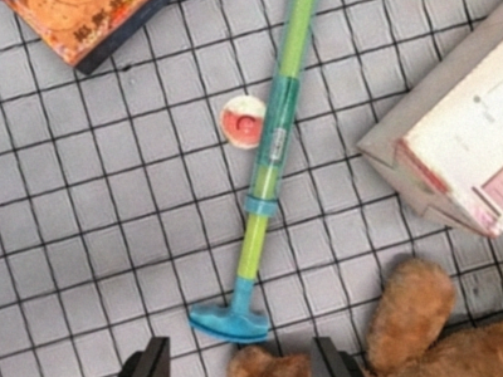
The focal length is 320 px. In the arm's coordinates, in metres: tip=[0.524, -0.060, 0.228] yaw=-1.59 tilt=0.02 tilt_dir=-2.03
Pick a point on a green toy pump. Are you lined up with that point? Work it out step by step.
Green toy pump: at (286, 68)
Where the gripper would land: (235, 238)
Error right in the picture ≈ 0.043 m
Error up in the picture ≈ 0.156 m
Picture right, in the arm's axes = (cos(yaw), sin(yaw)) = (cos(-1.59), sin(-1.59)) = (-0.019, -1.000)
Picture up, in the arm's axes = (-sin(yaw), cos(yaw)) = (1.000, -0.019)
Move = error right × picture right + error up × picture up = 0.043 × (-0.019, -1.000) + 0.156 × (1.000, -0.019) = (0.155, -0.046) m
Goal = tip + move = (0.524, -0.060) + (0.155, -0.046) = (0.679, -0.106) m
Distance to move = √(0.155² + (-0.046)²) = 0.162 m
Lined up (within 0.02 m)? 0.162 ≥ 0.02, so no
